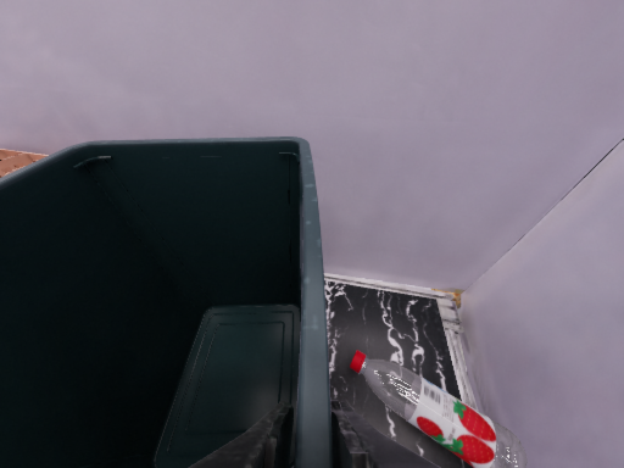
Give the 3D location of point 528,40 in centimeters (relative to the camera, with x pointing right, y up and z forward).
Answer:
(21.9, 19.6, 20.6)

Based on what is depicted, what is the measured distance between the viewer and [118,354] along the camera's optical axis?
0.256 metres

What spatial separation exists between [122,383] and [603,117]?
0.656 metres

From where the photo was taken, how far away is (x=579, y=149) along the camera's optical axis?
0.835ft

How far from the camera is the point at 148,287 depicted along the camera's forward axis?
0.304 m

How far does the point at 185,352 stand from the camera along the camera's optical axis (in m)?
0.381

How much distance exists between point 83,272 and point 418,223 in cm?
48.5

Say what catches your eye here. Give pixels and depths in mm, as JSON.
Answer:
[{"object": "plastic bottle", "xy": [484, 450], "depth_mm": 257}]

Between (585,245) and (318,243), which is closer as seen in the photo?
(318,243)

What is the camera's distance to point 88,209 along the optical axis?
23.0cm

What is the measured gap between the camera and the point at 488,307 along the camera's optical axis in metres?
0.395

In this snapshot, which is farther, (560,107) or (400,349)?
(400,349)

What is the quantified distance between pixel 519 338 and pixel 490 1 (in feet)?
1.417

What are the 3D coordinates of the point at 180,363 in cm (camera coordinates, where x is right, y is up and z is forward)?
(-23.6, -23.4, 36.6)

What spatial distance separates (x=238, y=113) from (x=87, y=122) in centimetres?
28.7

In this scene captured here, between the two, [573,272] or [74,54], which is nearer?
[573,272]

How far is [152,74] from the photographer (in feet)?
0.992

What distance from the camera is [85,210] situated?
0.747ft
